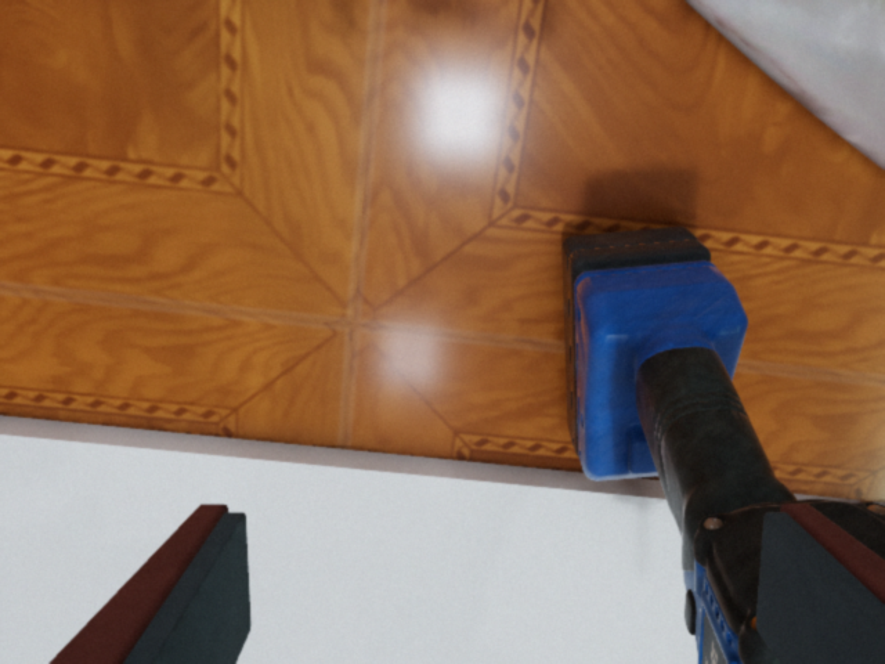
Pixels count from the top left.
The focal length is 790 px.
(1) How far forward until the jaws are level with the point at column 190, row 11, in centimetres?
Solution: 27.9 centimetres
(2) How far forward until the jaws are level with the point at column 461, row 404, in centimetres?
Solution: 33.7 centimetres
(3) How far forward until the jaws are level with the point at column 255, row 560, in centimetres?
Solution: 34.3 centimetres
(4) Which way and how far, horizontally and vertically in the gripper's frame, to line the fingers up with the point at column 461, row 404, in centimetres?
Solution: right: 0.2 centimetres, down: 7.1 centimetres
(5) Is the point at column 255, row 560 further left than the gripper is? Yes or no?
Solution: yes
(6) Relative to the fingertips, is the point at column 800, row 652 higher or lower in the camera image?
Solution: lower
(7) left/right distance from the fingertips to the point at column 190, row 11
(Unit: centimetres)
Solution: left: 13.2 centimetres
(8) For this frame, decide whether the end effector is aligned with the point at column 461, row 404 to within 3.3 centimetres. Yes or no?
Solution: no
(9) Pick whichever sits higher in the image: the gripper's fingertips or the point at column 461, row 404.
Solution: the point at column 461, row 404
